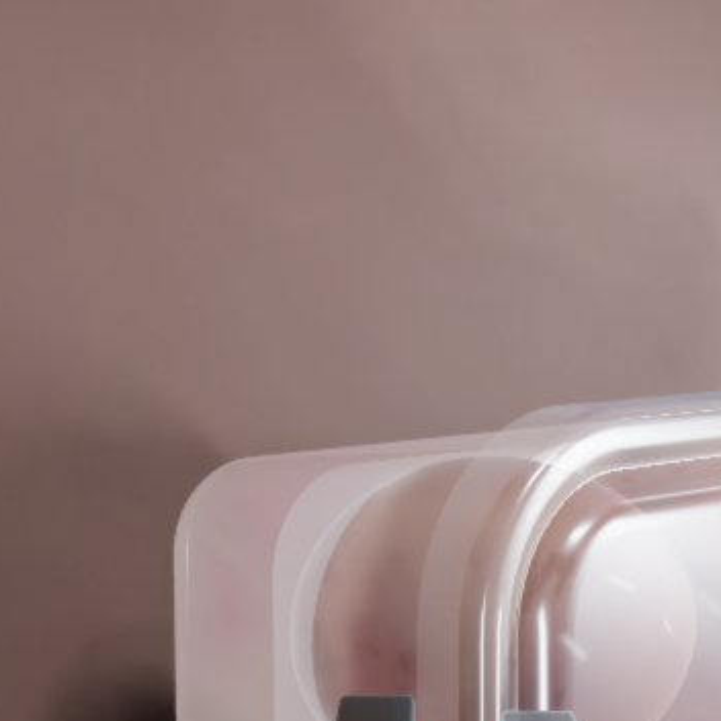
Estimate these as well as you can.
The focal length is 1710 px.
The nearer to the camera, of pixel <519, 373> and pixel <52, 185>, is pixel <52, 185>.
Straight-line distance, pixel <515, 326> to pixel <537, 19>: 5.0 cm.
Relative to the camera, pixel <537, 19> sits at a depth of 28.1 cm.
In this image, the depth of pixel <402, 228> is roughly 26.2 cm.
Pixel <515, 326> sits 28.0 cm from the camera.
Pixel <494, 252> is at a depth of 27.6 cm.
